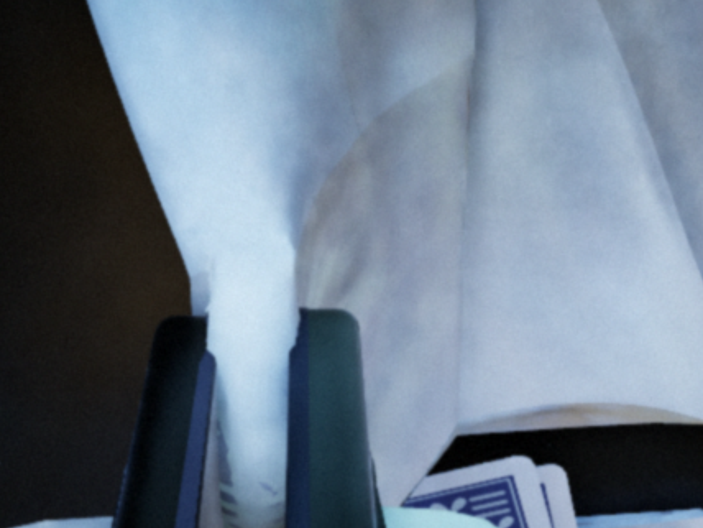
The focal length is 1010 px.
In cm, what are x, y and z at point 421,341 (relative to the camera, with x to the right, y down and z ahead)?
(1.2, 1.4, 17.7)

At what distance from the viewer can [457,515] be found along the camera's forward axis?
0.080m

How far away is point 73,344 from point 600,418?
0.355 ft

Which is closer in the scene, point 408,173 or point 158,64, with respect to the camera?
point 158,64

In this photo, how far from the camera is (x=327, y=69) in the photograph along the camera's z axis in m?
0.124

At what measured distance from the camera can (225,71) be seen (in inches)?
4.09

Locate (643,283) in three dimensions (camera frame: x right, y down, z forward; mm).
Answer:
(53, 4, 188)

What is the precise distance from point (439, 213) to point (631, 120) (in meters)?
0.036

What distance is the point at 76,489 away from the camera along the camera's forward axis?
222mm

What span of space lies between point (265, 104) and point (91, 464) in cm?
13.5

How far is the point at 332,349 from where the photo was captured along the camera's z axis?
9.3 centimetres

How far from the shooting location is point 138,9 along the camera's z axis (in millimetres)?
97

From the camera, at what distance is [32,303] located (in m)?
0.196

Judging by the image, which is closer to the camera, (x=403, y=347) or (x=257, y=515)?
(x=257, y=515)

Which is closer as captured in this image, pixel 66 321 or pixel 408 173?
pixel 408 173

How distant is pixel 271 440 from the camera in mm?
92

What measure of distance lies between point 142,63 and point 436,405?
110 mm

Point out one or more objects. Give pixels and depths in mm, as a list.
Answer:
- playing card (560, 507): 215 mm
